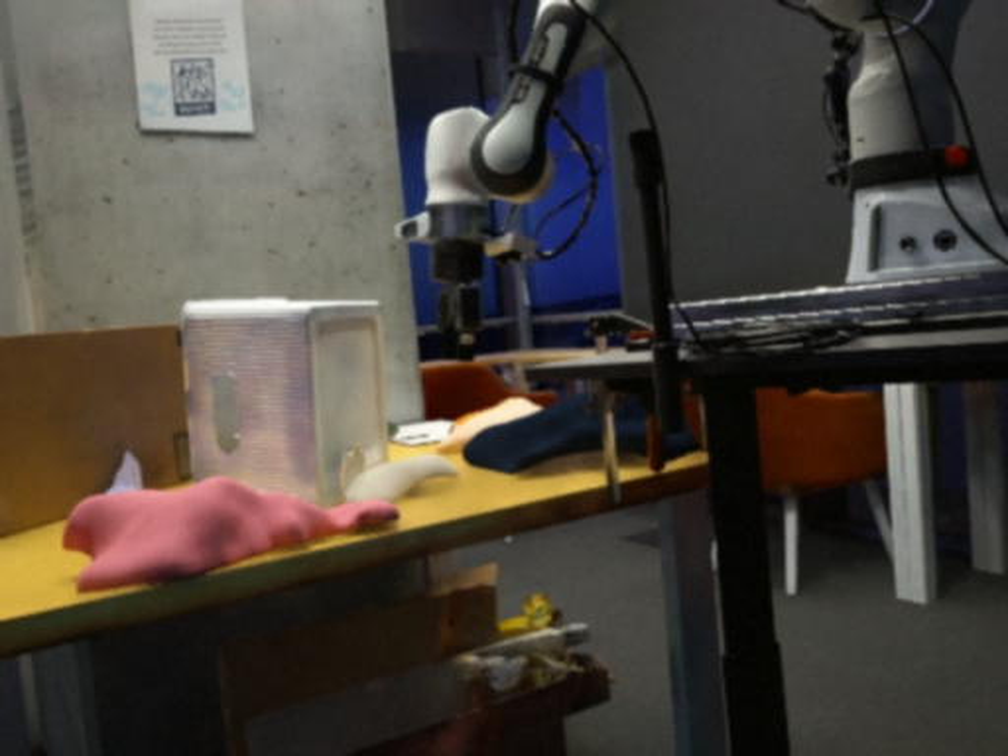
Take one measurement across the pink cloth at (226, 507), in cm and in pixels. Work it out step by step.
Actual size ~ 9.5 cm
Edges: (221, 476), (237, 563)
Apparent size = sqrt((237 - 221)**2 + (563 - 476)**2) = 88 px
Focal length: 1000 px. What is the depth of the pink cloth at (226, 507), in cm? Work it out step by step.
Depth = focal length * actual size / apparent size = 1000 * 9.5 / 88 = 108.0 cm
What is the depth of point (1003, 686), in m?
2.300
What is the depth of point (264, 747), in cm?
169.8
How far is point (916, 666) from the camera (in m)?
2.459
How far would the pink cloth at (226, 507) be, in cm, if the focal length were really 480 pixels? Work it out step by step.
Depth = focal length * actual size / apparent size = 480 * 9.5 / 88 = 51.8 cm
